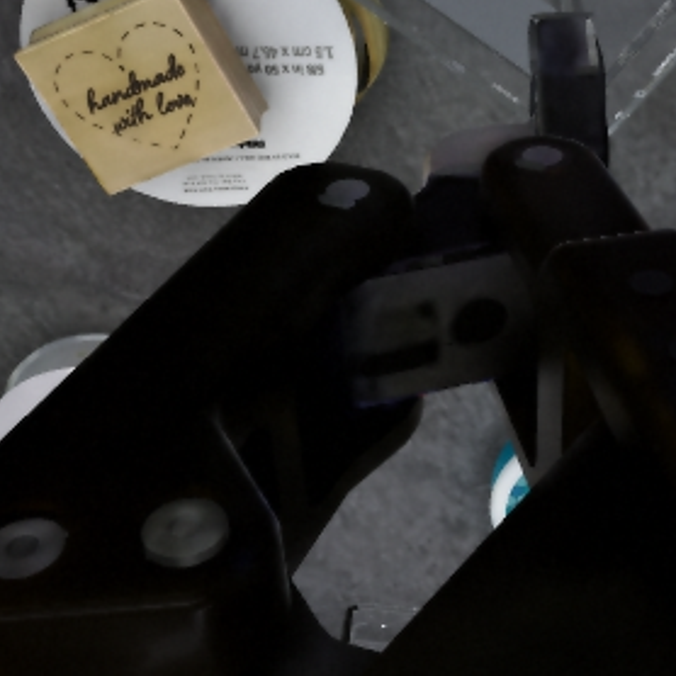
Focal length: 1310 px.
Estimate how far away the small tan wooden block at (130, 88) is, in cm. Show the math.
Actual size: about 5.4 cm
Endpoints: (58, 120), (233, 44)
Size in pixels = sqrt((233 - 58)^2 + (120 - 44)^2) = 191 px
Distance = focal length * actual size / size in pixels = 1310 * 5.4 / 191 = 37.0 cm
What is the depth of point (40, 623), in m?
0.078
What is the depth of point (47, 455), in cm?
8.8
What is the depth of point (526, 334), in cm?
12.9
